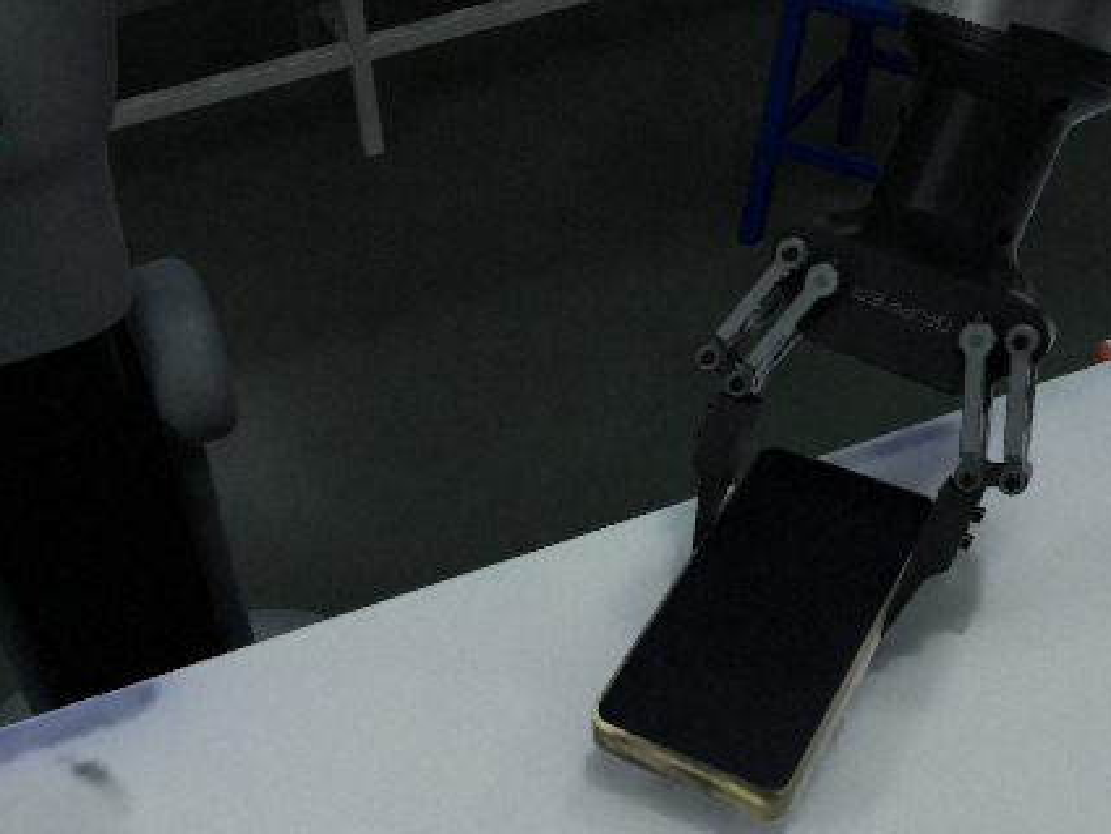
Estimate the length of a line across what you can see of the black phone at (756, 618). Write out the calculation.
Real size ≈ 7.1 cm
Opposite edges: (677, 577), (862, 674)
Size in the image = sqrt((862 - 677)^2 + (674 - 577)^2) = 209 px
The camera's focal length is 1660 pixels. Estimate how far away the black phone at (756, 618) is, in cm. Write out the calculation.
Distance = focal length * real size / size in the image = 1660 * 7.1 / 209 = 56.4 cm
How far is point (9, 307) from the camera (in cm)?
110.0
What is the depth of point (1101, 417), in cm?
66.4
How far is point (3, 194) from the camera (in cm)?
103.6
